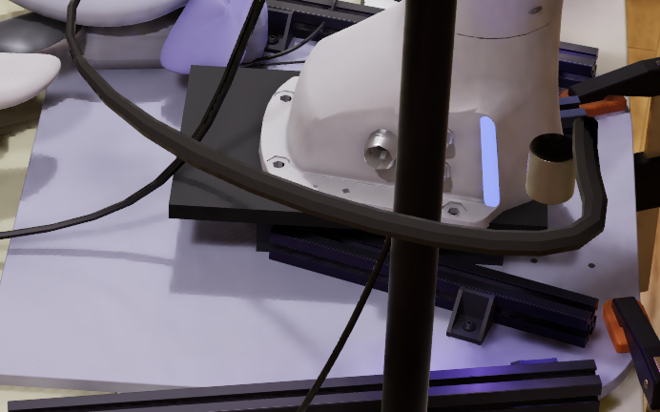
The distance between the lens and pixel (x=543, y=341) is 1.9m.
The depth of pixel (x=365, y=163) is 1.9m.
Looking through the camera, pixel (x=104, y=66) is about 2.2m away.
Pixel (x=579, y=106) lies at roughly 2.1m from the camera.
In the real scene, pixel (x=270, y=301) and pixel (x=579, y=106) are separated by 0.3m, point to point.
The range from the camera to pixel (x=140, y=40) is 2.1m.
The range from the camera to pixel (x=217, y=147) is 2.0m.
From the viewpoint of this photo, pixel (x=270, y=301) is 1.9m away.
